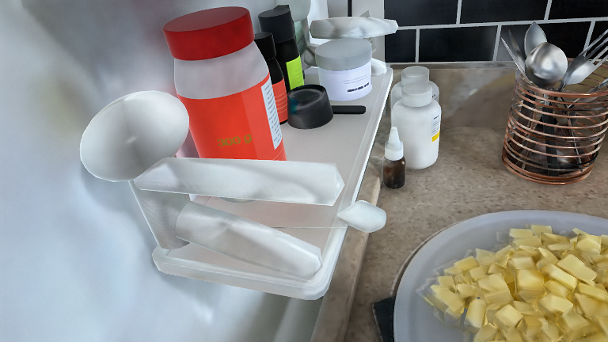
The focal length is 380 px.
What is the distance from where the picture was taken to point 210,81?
0.219 m

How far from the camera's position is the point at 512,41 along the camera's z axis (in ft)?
1.527

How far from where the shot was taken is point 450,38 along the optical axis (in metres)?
0.581

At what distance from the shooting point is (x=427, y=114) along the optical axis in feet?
1.649

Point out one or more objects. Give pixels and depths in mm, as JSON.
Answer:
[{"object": "fork", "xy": [579, 72], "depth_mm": 484}, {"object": "spoon", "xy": [547, 59], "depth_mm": 429}, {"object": "small brown dropper bottle", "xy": [396, 168], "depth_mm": 502}, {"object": "copper wire cutlery holder", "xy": [531, 170], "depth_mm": 506}]

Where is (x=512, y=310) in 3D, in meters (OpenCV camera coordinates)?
(0.175, 0.118, 0.322)

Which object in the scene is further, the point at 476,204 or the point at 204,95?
the point at 476,204

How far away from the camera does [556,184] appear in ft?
1.597

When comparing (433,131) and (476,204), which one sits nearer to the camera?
(476,204)

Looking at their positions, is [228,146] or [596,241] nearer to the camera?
[228,146]

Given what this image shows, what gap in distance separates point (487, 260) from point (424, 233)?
8.2 cm

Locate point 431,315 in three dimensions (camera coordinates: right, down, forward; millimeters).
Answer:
(119, 135, 357)

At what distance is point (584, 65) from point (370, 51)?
12.21 inches

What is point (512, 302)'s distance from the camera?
0.333 m

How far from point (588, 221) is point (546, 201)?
0.168ft

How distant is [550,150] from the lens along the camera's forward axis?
484 millimetres

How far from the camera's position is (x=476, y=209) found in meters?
0.475

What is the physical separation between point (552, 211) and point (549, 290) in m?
0.153
